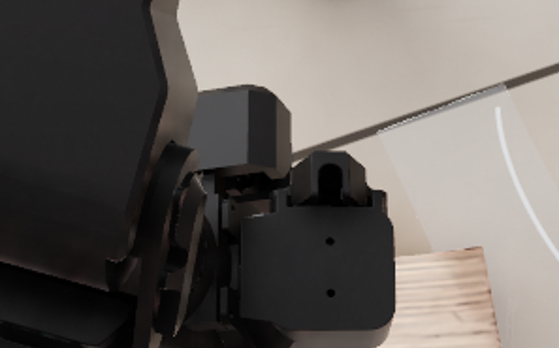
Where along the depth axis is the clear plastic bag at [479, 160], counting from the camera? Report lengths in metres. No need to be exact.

0.74

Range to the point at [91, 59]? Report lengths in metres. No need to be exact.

0.36

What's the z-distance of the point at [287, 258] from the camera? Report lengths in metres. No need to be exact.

0.49

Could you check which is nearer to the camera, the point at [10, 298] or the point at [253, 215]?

point at [10, 298]

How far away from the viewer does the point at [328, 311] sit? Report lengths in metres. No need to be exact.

0.48

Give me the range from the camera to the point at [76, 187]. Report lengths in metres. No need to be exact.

0.35

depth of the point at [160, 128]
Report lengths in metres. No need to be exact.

0.36

